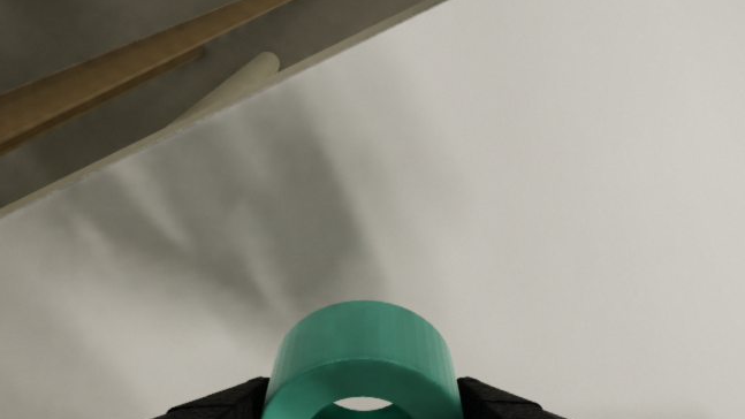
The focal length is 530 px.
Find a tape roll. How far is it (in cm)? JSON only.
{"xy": [388, 338], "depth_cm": 10.7}
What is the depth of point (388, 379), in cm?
10.3
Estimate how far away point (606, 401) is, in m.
0.171
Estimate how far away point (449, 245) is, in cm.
15.1
